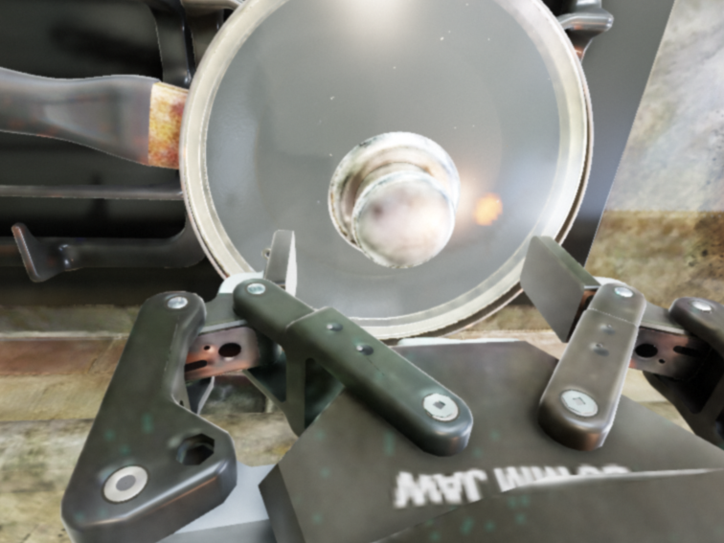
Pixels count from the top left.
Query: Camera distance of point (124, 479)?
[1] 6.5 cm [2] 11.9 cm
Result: 1
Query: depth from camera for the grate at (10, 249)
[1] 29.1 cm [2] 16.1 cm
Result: 1
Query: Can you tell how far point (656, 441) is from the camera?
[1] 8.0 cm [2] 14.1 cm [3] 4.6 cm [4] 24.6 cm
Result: 1
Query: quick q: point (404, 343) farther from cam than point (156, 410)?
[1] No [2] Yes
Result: 2
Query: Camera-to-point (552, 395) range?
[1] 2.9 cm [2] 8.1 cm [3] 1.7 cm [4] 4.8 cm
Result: 2
